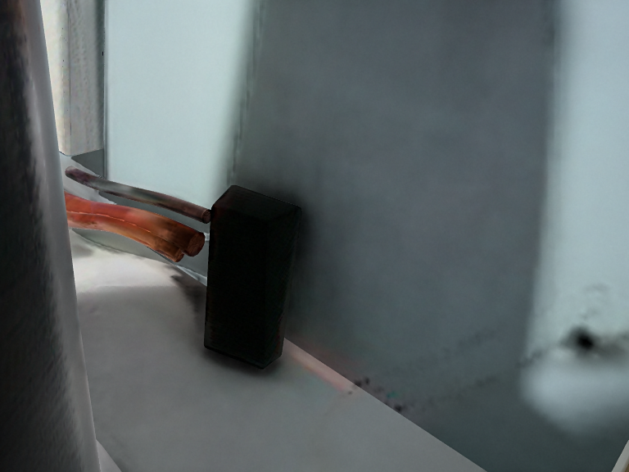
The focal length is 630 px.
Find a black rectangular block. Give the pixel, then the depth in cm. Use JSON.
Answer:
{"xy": [249, 274], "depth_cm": 17.8}

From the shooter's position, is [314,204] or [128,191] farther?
[128,191]

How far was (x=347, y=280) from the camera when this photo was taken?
183mm

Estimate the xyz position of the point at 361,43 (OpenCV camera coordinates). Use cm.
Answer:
(1.2, -4.8, 15.6)

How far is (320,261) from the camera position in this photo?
0.187 meters

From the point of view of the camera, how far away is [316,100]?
0.558 ft

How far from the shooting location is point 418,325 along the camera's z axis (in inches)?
6.80

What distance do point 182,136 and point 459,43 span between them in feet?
0.331

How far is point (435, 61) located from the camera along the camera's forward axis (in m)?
0.146

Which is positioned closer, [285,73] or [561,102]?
[561,102]

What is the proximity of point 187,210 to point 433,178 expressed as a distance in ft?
0.250

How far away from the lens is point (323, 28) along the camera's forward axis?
6.36 inches

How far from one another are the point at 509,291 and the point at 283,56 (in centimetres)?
8.6

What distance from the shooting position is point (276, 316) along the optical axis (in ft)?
0.616

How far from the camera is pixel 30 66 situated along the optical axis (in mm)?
63

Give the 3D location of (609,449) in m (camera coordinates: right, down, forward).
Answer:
(0.070, 0.051, 0.150)

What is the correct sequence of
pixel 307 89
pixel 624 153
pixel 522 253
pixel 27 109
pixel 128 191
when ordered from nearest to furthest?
pixel 27 109 < pixel 624 153 < pixel 522 253 < pixel 307 89 < pixel 128 191

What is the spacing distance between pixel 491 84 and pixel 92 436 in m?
0.106
